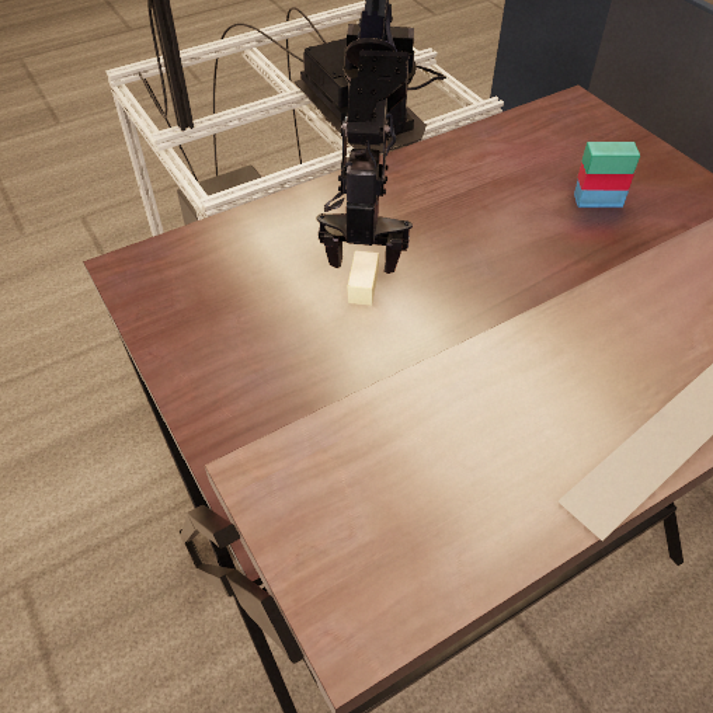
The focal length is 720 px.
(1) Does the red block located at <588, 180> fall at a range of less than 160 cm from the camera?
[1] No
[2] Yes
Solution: 2
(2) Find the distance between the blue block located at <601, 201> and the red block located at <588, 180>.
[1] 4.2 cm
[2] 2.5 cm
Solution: 1
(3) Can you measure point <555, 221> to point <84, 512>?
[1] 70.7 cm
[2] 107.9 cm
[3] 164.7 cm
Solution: 2
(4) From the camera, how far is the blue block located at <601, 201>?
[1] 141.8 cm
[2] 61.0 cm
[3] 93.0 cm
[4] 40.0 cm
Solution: 3
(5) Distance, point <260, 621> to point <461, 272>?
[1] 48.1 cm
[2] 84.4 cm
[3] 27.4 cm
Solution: 1
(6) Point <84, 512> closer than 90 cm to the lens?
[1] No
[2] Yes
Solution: 1
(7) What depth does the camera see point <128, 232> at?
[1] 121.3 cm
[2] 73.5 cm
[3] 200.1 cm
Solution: 3
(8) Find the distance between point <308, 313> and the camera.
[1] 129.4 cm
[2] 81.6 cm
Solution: 2
